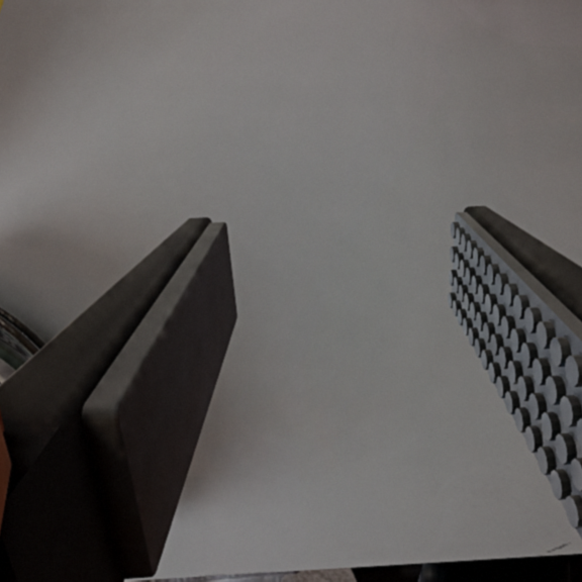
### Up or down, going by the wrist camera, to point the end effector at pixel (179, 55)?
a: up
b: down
a

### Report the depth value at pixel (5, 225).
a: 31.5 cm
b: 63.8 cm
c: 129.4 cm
a

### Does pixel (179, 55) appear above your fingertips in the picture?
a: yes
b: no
a

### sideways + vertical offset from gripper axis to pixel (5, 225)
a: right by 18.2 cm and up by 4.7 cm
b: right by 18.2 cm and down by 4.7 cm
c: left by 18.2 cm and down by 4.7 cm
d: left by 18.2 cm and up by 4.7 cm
c

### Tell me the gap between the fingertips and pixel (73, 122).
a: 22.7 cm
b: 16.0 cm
a

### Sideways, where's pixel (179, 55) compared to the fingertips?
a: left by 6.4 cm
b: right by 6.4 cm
a

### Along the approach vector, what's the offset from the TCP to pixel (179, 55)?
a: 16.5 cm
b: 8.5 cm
a

